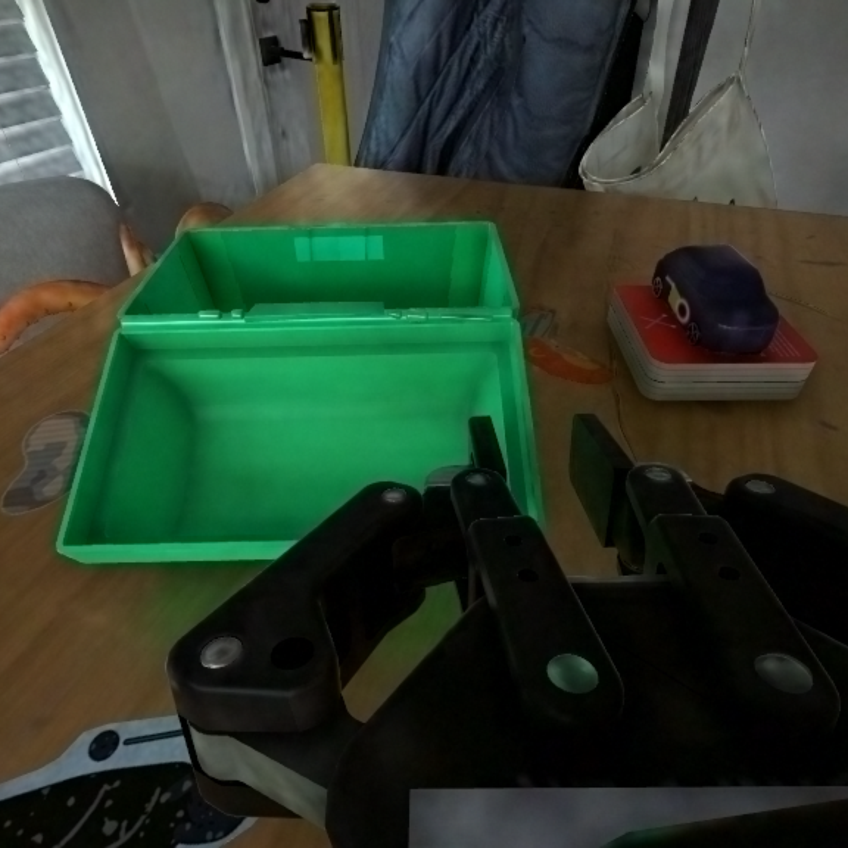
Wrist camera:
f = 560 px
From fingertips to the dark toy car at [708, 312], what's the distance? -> 121mm
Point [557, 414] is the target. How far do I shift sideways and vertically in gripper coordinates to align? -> 26mm right / 22mm down
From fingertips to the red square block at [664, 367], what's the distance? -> 104mm
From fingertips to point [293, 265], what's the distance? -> 152mm
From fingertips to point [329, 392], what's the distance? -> 83mm
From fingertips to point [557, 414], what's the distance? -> 82mm
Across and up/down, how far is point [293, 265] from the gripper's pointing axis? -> 93mm left / 35mm up
